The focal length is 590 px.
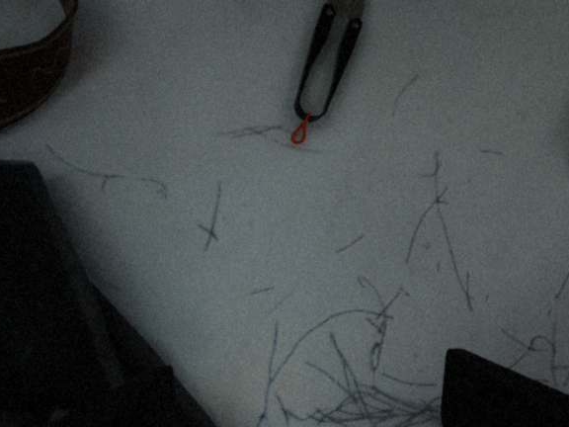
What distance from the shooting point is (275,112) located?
0.339 m

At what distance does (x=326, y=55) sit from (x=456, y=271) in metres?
0.152

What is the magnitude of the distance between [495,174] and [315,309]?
151mm

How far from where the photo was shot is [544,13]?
1.364 feet

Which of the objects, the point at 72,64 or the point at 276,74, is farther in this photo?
the point at 276,74

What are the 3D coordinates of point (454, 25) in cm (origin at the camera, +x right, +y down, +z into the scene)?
(11.3, -12.5, 39.0)

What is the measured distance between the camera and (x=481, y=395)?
0.081 m

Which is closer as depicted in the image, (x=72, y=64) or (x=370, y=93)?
(x=72, y=64)

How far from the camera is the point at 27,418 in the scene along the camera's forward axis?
0.771ft

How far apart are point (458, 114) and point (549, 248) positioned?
4.14 inches

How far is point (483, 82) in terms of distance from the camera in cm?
38.8

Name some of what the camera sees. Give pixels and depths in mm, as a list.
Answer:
- black thread snips (318, 39): 347 mm

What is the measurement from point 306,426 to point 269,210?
0.383ft

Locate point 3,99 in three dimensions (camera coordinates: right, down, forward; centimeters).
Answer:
(-13.4, -5.4, 28.5)

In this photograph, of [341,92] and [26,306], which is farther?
[341,92]

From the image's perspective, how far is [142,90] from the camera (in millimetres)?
319

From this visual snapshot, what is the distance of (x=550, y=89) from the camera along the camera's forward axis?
0.404 meters

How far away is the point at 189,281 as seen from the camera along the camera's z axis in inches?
12.06
